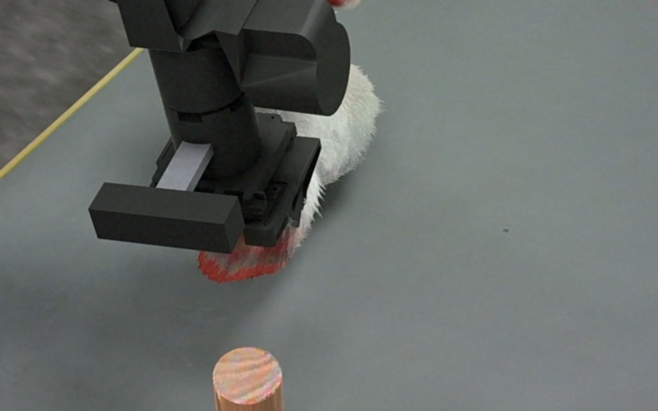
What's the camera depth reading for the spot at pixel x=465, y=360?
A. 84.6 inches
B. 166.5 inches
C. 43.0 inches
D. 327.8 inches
C
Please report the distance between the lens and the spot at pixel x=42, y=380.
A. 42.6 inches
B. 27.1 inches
A
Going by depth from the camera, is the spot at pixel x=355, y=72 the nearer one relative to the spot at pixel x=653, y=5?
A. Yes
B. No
A
